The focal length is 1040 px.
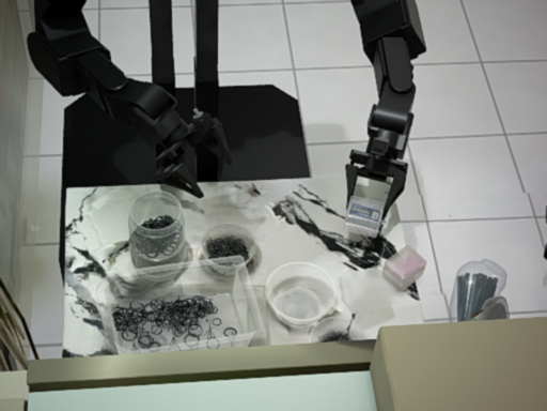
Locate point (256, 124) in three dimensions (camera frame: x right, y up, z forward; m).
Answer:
(-0.042, 0.207, 2.660)

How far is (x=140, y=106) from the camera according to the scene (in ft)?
5.855

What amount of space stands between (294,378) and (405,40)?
0.908 metres

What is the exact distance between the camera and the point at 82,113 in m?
2.653

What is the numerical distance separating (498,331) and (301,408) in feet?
0.810

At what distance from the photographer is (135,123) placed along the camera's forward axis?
181.2 centimetres

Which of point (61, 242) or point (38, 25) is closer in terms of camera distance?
point (38, 25)

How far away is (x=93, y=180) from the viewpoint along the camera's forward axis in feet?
8.253

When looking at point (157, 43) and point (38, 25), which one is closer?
point (38, 25)

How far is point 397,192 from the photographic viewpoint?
71.08 inches

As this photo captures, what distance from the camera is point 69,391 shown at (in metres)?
1.226

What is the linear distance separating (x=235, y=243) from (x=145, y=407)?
2.109 ft

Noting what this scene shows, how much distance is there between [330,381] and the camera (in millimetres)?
1253

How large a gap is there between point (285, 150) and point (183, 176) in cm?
84.2

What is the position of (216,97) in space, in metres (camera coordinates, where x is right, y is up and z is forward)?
(-0.126, 0.237, 2.293)

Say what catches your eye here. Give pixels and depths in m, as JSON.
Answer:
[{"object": "clear container", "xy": [147, 242], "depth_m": 1.694}, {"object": "clear bowl", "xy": [309, 295], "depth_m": 1.784}]

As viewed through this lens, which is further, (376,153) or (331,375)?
(376,153)

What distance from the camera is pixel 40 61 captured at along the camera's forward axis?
1.990 metres
